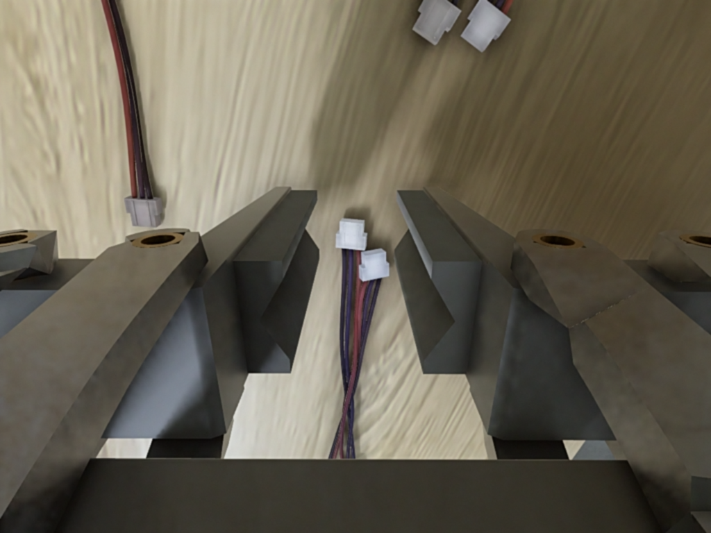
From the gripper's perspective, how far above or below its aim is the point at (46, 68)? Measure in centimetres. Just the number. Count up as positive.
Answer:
4.3
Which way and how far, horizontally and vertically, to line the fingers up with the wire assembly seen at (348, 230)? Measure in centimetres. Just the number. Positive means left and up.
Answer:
(0.3, -0.5)
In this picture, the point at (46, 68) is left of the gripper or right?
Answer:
left
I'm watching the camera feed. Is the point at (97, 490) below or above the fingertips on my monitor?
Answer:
below
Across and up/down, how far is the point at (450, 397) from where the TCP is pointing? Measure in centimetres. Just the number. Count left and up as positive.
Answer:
(-3.9, -8.0)
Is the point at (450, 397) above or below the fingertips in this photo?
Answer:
below
